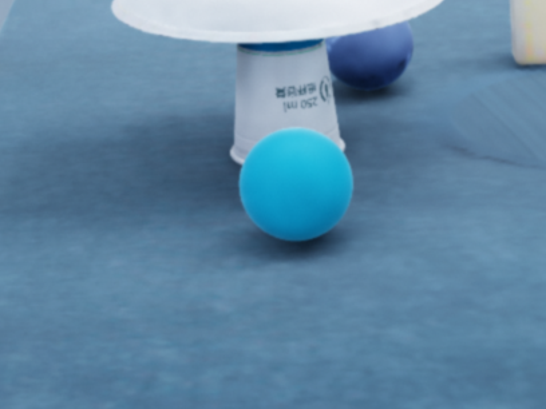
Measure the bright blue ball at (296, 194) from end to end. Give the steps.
True span: about 6.2 cm
Edges: (296, 127), (296, 240)
Apparent span = 240 - 127 = 113 px
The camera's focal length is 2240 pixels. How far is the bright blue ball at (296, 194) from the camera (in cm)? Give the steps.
Depth = focal length * true span / apparent span = 2240 * 6.2 / 113 = 122.9 cm
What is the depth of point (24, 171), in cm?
138.8
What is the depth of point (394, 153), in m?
1.389
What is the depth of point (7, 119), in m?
1.491
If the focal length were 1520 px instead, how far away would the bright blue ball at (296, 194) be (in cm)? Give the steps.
Depth = focal length * true span / apparent span = 1520 * 6.2 / 113 = 83.4 cm
